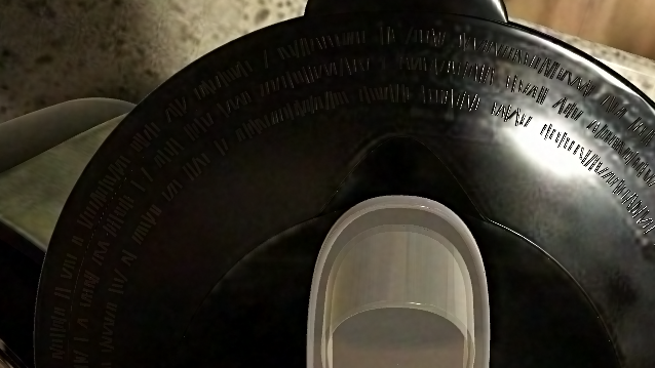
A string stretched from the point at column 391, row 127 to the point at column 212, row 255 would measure 4.2 cm.
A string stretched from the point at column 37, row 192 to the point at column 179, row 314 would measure 12.9 cm.
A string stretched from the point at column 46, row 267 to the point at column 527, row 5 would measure 119.7 cm.
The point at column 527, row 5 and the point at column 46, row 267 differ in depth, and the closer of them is the point at column 46, row 267.
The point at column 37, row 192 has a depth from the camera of 26.7 cm.
